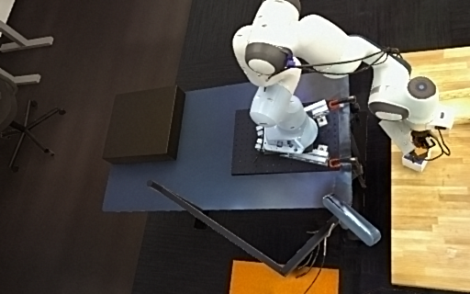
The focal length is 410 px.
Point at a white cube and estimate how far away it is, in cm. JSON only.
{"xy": [421, 163], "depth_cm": 143.8}
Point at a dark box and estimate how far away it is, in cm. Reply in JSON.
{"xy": [143, 132], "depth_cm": 191.7}
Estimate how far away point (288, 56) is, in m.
0.978
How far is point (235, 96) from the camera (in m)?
1.907
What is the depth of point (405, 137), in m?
1.209
